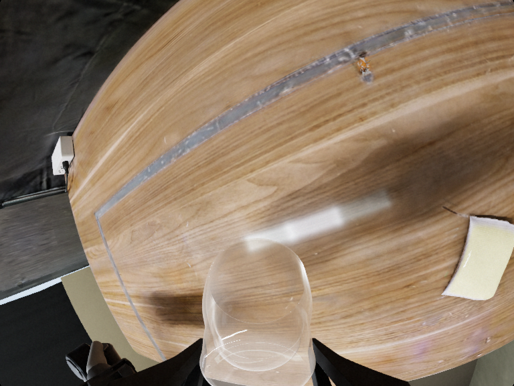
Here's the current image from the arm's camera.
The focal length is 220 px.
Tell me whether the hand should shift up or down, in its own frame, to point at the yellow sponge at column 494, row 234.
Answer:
Up
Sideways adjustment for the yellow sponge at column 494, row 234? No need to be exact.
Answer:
25 cm to the right
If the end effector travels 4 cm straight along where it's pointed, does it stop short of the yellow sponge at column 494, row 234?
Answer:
No
